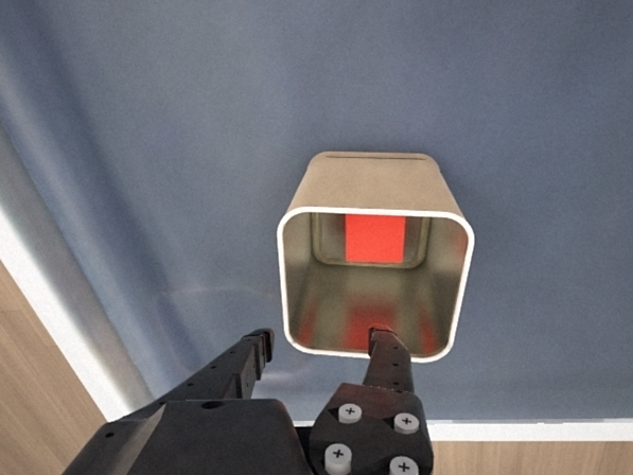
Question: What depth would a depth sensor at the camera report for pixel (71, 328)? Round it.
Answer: about 26 cm

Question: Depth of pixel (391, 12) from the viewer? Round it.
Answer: about 17 cm

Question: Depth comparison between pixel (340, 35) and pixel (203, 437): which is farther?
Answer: pixel (340, 35)

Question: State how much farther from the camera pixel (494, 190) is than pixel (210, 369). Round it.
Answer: about 10 cm

